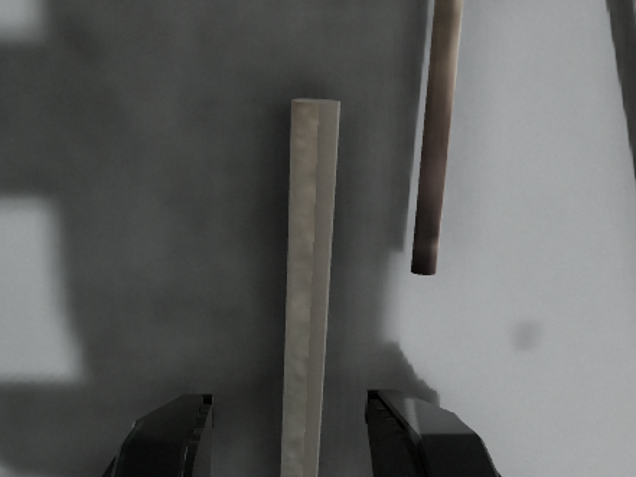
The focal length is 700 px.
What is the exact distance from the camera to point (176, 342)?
111 millimetres

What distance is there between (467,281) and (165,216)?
0.048 metres

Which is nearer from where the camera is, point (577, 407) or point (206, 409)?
point (206, 409)

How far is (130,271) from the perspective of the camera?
4.24 inches

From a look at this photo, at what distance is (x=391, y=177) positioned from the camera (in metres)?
0.106

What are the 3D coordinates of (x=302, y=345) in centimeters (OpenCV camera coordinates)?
(-0.2, 1.6, 10.7)

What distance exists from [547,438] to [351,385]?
1.40 inches

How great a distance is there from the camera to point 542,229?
11.0 centimetres

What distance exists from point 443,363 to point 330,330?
0.020 meters

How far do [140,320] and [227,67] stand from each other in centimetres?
4.1

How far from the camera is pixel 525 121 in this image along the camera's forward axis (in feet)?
0.344

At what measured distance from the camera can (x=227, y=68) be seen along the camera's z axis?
10.0 cm

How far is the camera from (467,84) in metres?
0.103

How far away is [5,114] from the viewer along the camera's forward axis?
0.100m

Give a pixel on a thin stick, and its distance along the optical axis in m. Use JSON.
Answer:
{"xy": [307, 293], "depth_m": 0.104}

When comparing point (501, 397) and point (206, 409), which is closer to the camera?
point (206, 409)

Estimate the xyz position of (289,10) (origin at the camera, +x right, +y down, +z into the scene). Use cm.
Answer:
(-0.4, -3.1, 9.9)

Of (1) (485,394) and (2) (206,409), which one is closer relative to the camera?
(2) (206,409)
